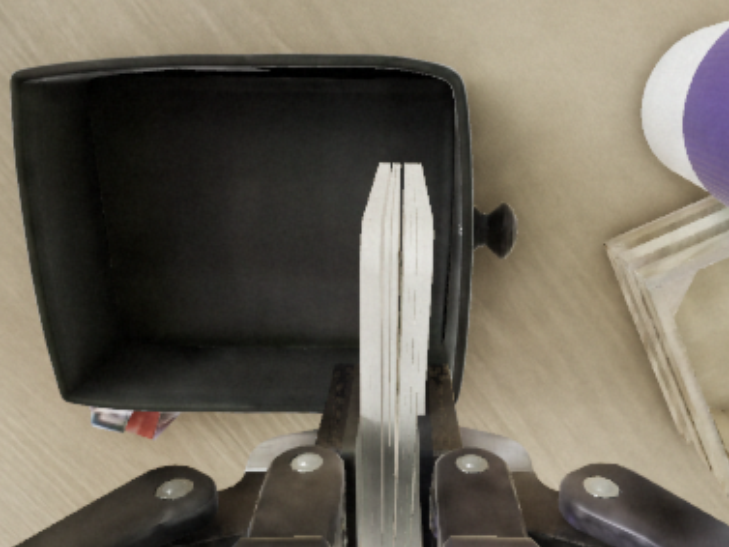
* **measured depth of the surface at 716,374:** 31.5 cm
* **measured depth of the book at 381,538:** 13.1 cm
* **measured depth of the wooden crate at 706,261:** 24.5 cm
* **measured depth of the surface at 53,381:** 34.9 cm
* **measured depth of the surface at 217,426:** 35.0 cm
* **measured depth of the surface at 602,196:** 30.1 cm
